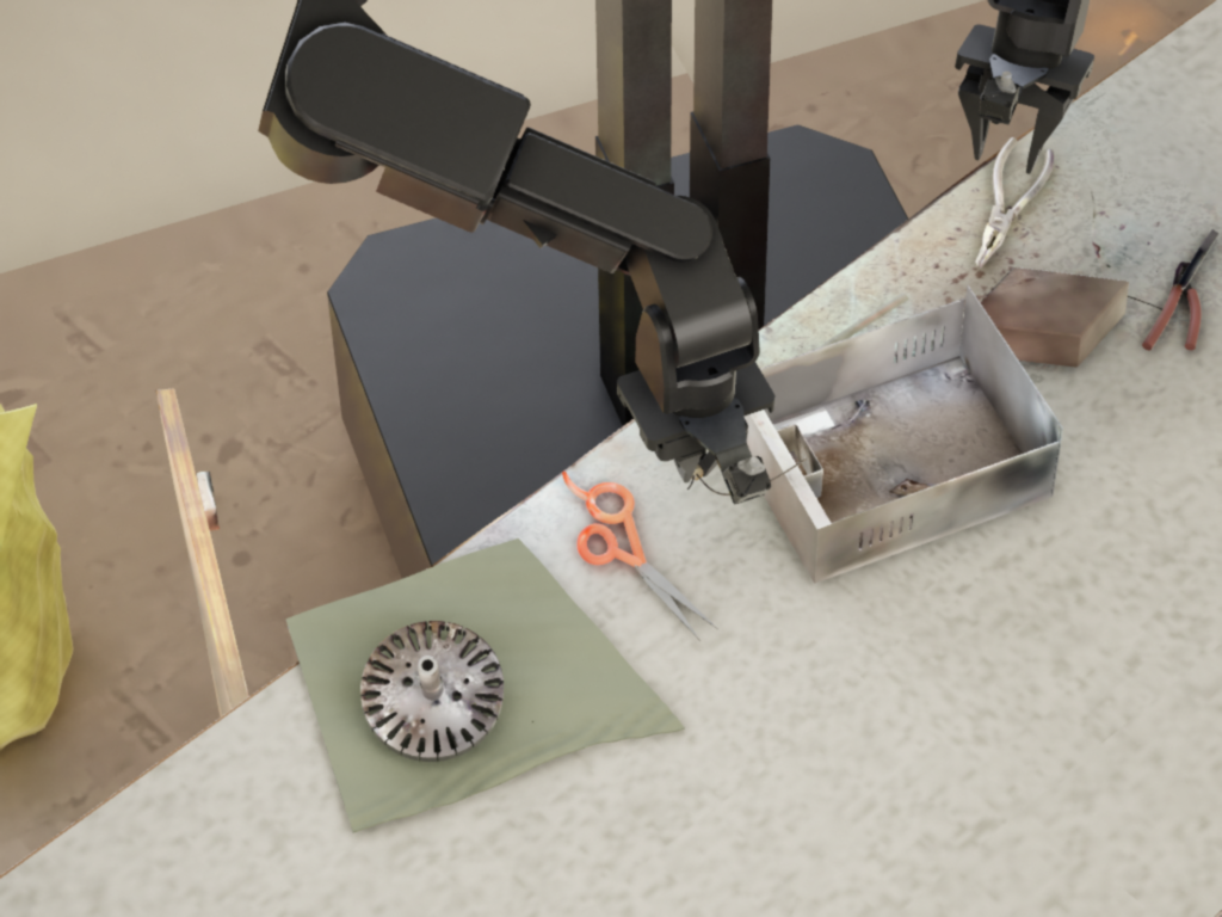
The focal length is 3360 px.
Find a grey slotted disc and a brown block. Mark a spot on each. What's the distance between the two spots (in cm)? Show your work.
Grey slotted disc: at (434, 711), depth ≈ 250.3 cm
Brown block: at (1025, 313), depth ≈ 272.1 cm
Difference in the image plane ≈ 55.8 cm
Depth difference = 272.1 - 250.3 = 21.8 cm
Total distance = √(difference in the image plane² + depth difference²) = √(55.8² + 21.8²) = 59.9 cm
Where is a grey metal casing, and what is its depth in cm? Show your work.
Position in the image: (981, 408)
Opposite edges: (861, 333), (943, 537)
Size in pixels = √((943 - 861)² + (537 - 333)²) = 220 px
Actual size ≈ 17.9 cm
Distance = focal length × actual size / size in pixels = 3360 × 17.9 / 220 = 273.4 cm
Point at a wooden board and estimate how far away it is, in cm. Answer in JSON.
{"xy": [210, 586], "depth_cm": 265.9}
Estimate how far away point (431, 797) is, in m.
2.485
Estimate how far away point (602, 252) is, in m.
2.388
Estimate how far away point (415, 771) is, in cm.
249.9
